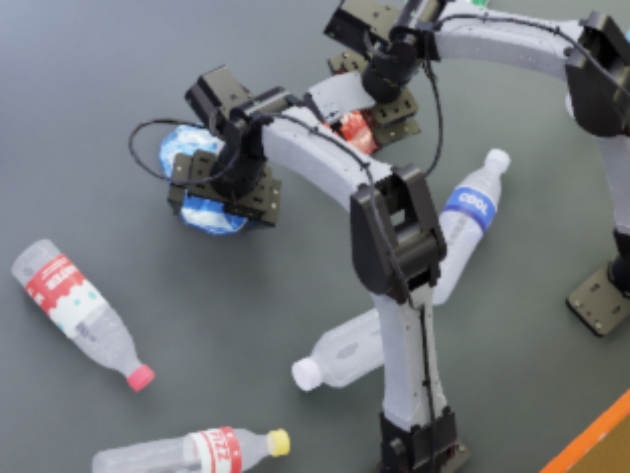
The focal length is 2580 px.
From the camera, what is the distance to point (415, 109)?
3326 millimetres

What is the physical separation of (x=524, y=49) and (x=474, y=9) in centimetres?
9.0

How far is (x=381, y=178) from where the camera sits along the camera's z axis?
292.7 centimetres

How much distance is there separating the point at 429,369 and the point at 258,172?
330 mm

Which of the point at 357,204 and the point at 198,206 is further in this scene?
the point at 198,206

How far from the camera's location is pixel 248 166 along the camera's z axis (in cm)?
311.9

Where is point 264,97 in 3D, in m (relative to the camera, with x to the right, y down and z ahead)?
(-0.060, -0.165, 3.059)

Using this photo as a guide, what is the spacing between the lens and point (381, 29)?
3214 mm

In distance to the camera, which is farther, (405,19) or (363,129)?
(363,129)

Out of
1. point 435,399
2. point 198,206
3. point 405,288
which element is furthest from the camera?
point 198,206

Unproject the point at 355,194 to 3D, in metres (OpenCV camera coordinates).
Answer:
(0.045, -0.047, 2.901)

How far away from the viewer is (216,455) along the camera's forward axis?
3.08m

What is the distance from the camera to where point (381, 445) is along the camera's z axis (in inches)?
121.64

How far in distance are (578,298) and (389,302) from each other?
0.49 m

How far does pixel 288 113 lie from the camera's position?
3033mm

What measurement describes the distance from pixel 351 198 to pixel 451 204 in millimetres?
467

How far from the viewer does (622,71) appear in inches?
122.92
